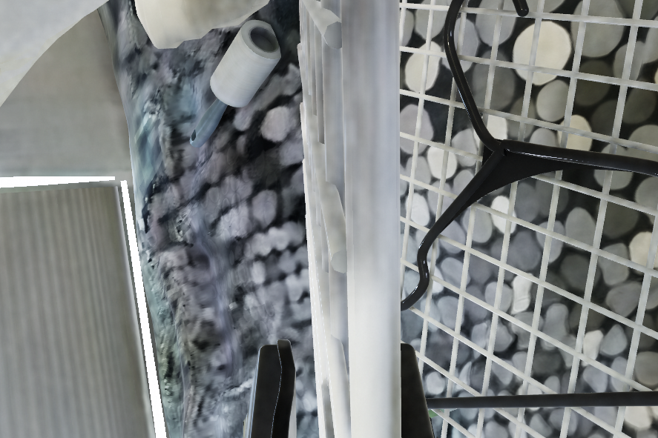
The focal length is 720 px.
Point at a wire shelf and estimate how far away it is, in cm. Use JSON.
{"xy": [343, 287], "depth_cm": 11.8}
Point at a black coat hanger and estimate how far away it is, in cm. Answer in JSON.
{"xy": [499, 158], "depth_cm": 38.4}
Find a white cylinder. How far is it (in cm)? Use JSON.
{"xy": [228, 84], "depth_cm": 91.8}
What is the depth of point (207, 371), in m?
1.08
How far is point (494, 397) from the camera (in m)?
0.40
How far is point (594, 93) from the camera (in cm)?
49.6
